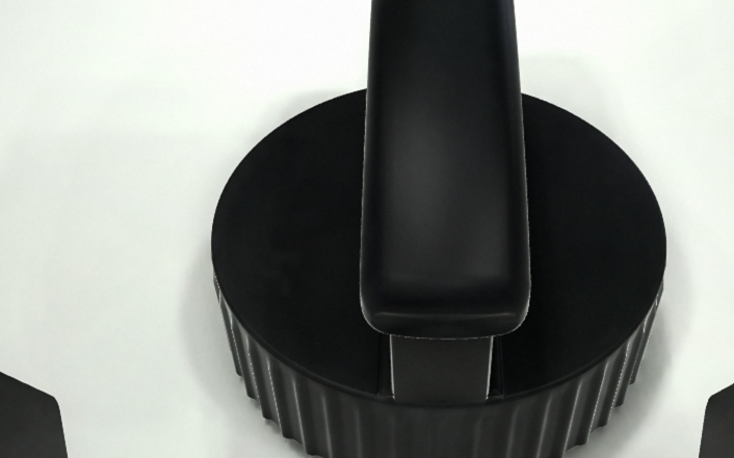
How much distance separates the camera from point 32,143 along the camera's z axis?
0.689ft

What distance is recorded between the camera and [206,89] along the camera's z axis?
220mm

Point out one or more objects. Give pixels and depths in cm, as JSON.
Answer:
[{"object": "black bottle lid", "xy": [517, 251], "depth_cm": 10.7}]

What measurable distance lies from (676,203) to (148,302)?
9.5 centimetres

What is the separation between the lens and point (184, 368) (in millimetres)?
171

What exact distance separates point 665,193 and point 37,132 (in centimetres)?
12.1

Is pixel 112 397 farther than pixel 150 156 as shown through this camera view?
No

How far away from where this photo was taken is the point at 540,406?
0.464 ft

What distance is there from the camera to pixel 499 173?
0.11 meters

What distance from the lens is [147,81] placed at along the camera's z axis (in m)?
0.22

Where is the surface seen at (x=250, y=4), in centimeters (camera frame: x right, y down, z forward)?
(-2.6, -5.0, 24.1)

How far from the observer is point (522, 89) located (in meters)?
0.22

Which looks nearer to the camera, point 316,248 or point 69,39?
point 316,248

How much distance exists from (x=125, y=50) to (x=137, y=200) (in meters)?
0.05

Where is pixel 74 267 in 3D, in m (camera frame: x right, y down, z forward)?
(-0.050, 0.007, 0.187)

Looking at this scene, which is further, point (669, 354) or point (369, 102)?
point (669, 354)

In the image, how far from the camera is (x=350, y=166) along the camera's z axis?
17.0 cm

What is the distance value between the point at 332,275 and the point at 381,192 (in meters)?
0.05
